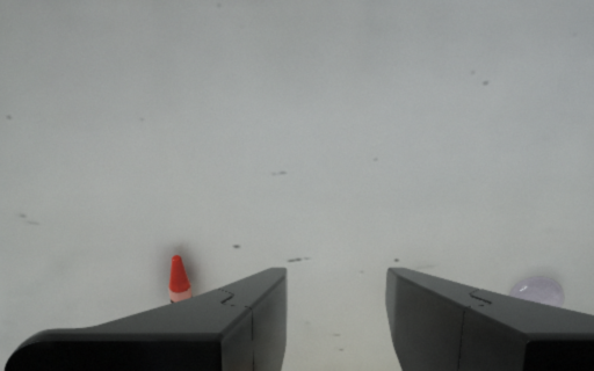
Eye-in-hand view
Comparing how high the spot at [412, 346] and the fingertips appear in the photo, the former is lower.
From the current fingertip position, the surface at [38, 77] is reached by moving 83 millimeters left, 44 millimeters up and 38 millimeters forward.
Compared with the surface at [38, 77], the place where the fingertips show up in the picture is lower.
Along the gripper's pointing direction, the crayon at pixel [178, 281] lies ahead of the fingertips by 54 millimeters.
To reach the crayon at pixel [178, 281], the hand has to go left.
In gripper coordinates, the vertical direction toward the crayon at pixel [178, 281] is down.
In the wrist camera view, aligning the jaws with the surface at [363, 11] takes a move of 8 millimeters right and 63 millimeters up.
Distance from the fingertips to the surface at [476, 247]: 79 millimeters.
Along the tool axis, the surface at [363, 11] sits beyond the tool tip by 31 millimeters.
